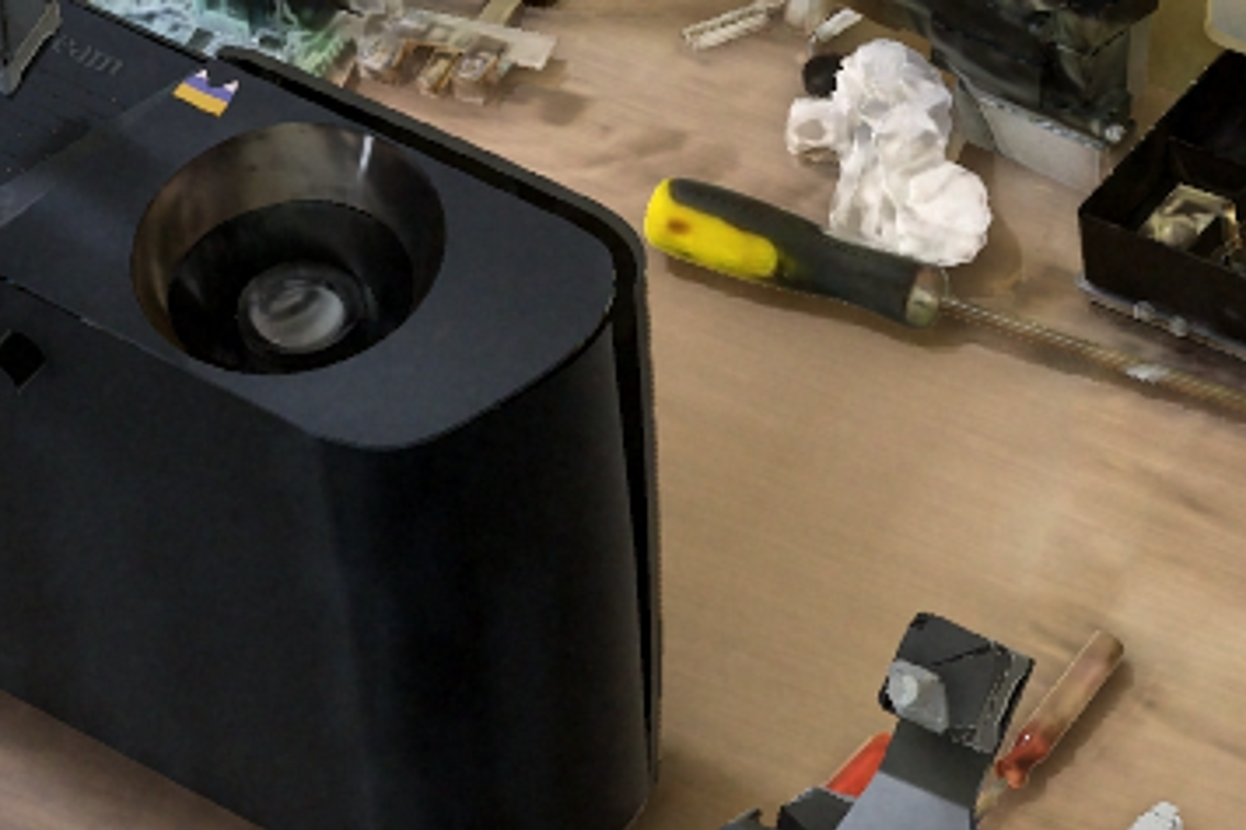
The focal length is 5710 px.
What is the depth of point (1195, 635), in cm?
176.7
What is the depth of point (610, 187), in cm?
190.0
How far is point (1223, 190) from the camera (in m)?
1.85
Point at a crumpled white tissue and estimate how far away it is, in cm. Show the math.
Position in the image: (904, 180)
Endpoints: (833, 199), (961, 126)
Apparent size = √((961 - 833)² + (199 - 126)²) = 147 px
Actual size ≈ 5.0 cm
Depth = focal length · actual size / apparent size = 5710 · 5.0 / 147 = 194.2 cm
